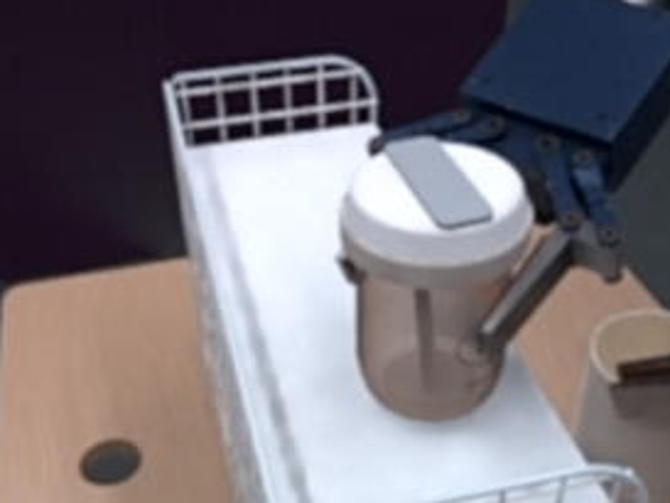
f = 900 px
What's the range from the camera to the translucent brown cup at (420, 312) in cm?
The camera is 37.3 cm from the translucent brown cup at (420, 312).
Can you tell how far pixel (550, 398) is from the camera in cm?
Its depth is about 72.4 cm.
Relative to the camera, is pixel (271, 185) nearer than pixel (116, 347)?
Yes.
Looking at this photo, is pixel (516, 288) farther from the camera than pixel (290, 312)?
No.
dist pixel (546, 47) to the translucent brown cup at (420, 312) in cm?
Around 15.5 cm, point to point.
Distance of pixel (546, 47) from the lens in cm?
Approximately 44.0 cm.
